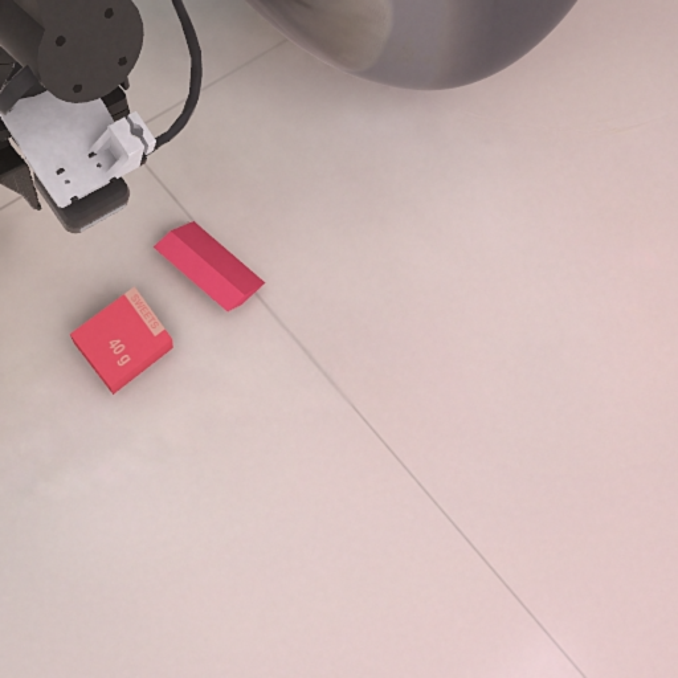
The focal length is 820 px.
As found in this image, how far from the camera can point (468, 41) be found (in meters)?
0.64

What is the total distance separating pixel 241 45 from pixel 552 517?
517 millimetres

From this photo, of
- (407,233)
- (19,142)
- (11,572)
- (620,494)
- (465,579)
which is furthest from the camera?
(407,233)

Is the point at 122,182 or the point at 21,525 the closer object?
the point at 122,182

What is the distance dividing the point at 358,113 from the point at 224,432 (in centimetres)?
33.2

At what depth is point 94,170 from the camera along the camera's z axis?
0.46 metres

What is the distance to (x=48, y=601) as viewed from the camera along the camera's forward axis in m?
0.60

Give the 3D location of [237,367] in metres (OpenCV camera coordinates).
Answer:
(-0.084, 0.024, 0.681)

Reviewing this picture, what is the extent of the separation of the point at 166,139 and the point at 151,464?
271 millimetres

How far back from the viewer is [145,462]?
644mm

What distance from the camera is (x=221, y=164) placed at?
0.74 metres

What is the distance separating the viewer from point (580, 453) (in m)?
0.70

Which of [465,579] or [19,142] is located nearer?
[19,142]

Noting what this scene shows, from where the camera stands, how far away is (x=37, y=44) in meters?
0.36

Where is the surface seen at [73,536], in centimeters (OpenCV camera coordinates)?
(-19.9, 14.9, 61.8)

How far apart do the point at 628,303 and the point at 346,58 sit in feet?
1.13

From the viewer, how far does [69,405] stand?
2.129 ft
